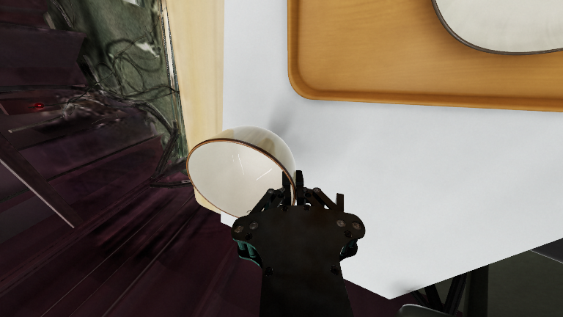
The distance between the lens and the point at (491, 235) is 23.8 cm.
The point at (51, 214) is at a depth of 91.1 cm.
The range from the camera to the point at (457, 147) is 19.0 cm.
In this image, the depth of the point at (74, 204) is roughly 98.5 cm.
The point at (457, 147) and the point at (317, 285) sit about 22.9 cm from each other.
